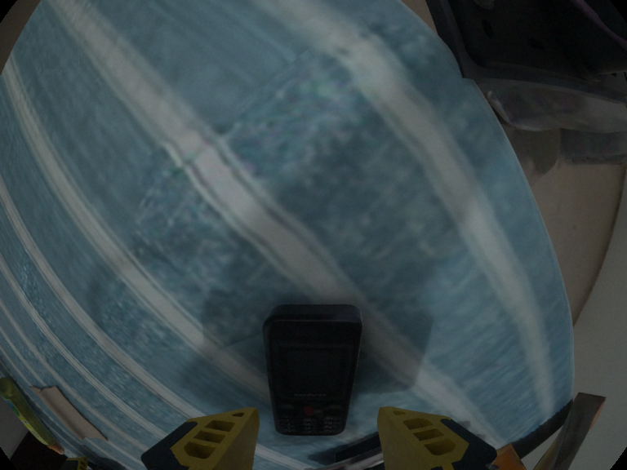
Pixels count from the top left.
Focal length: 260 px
> Depth to the creased tan sheet @ 97,433, please.
approximately 6.9 inches
> What is the depth value of the black keypad phone @ 315,376?
approximately 4.5 inches
> Is pixel 536,77 farther from the camera than pixel 60,370, or is it the other way around?
pixel 60,370
> Tell me the distance between the camera and pixel 225,92.
approximately 3.6 inches
> Is the gap between the camera and pixel 107,289 smaller than 7 inches? Yes or no?
yes
> Give me the depth of pixel 330,43.
approximately 3.4 inches
> is the camera less than 7 inches away from pixel 325,221
Yes or no?
yes
> Less than 2 inches between the lens and pixel 279,146? Yes or no?
no
